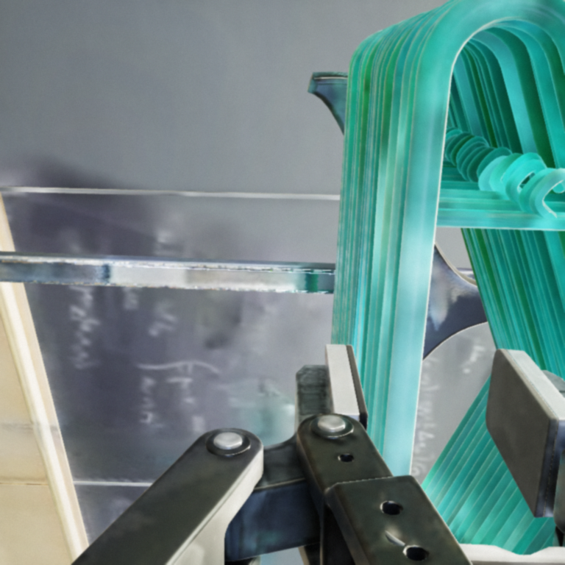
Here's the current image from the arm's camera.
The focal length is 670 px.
Q: Is the green hanger located at [407, 396] within 0.045 metres of the gripper's line of approach?
(A) Yes
(B) No
A: (A)
Q: In gripper-forward terms, how far away is the green hanger located at [407, 396] from the tips?
(A) 0.020 metres
(B) 0.033 metres
(C) 0.012 metres
(D) 0.054 metres
A: (B)
Q: Tell me whether the surface at [468, 12] is above or below the gripper axis in the wrist view, and how far.
(A) up 0.087 metres
(B) down 0.087 metres
A: (A)
Q: If the end effector travels 0.043 metres straight along where it's pointed, does it stop short of the surface at [468, 12]?
(A) No
(B) Yes
A: (A)
Q: What's the left-right separation from the fingertips to the surface at [529, 243]?
(A) right 0.064 metres
(B) left 0.064 metres
A: (A)
Q: Robot, how far up or down in your own frame do you need to shift to line up with the surface at [407, 237]?
(A) down 0.028 metres
(B) up 0.028 metres
A: (B)
Q: sideways offset the surface at [468, 12] vs gripper
Use m.
A: Right 0.014 metres.
